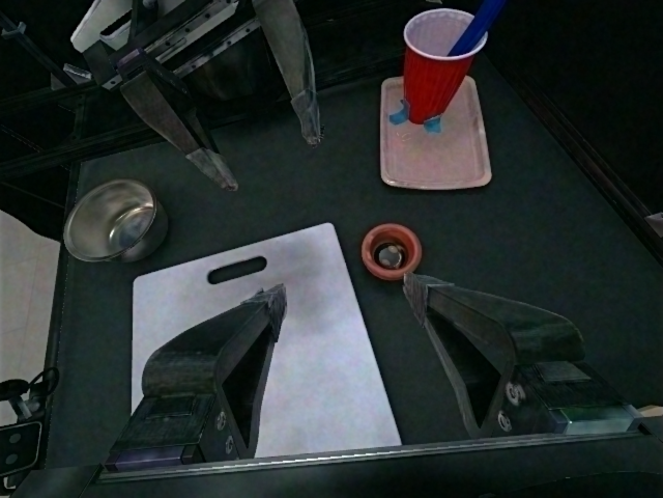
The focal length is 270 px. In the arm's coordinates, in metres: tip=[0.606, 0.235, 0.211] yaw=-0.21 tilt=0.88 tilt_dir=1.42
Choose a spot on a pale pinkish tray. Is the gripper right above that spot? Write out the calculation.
Pale pinkish tray: at (420, 134)
Going straight down, the gripper lands at: (350, 322)
Offset right in the image ≈ 0.133 m
Offset up in the image ≈ 0.271 m
Image right, in the arm's axes = (cos(yaw), sin(yaw)) = (cos(-0.21), sin(-0.21)) = (0.978, -0.208)
Image up, in the arm's axes = (-sin(yaw), cos(yaw)) = (0.208, 0.978)
Move = offset right · image right + offset up · image up = 0.133 · (0.978, -0.208) + 0.271 · (0.208, 0.978) = (0.186, 0.237) m
New position = tip + move = (0.606, 0.235) + (0.186, 0.237) = (0.792, 0.472) m
Distance to move = √(0.186² + 0.237²) = 0.301 m
Lined up (within 0.02 m)? 0.301 ≥ 0.02, so no
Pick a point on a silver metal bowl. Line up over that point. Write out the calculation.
Silver metal bowl: at (117, 220)
Going straight down, the gripper lands at: (350, 322)
Offset right in the image ≈ -0.330 m
Offset up in the image ≈ 0.174 m
Image right, in the arm's axes = (cos(yaw), sin(yaw)) = (cos(-0.21), sin(-0.21)) = (0.978, -0.208)
Image up, in the arm's axes = (-sin(yaw), cos(yaw)) = (0.208, 0.978)
Move = offset right · image right + offset up · image up = -0.330 · (0.978, -0.208) + 0.174 · (0.208, 0.978) = (-0.287, 0.239) m
New position = tip + move = (0.606, 0.235) + (-0.287, 0.239) = (0.319, 0.474) m
Distance to move = √((-0.287)² + 0.239²) = 0.373 m
Already lined up (within 0.02 m)? 0.373 ≥ 0.02, so no
